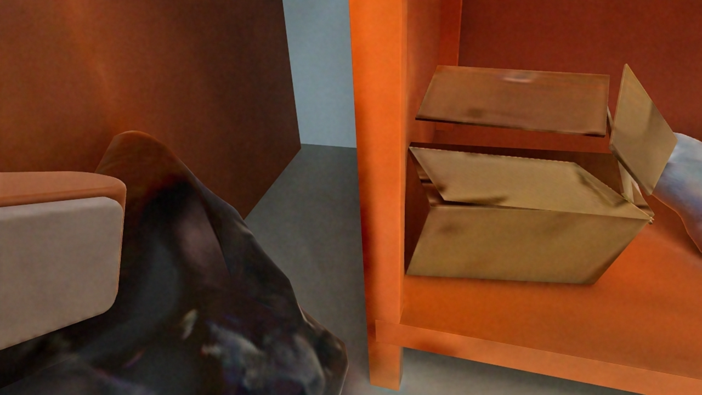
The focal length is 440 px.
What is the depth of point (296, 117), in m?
1.29
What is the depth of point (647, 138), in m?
0.53
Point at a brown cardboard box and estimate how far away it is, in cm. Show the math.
Location: (445, 218)
Endpoints: (407, 164), (659, 176)
Span in the image = √((659 - 407)² + (176 - 164)²) = 252 px
Actual span ≈ 31.0 cm
Depth = focal length · actual span / span in the image = 440 · 31.0 / 252 = 54.1 cm
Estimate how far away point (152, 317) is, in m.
0.44
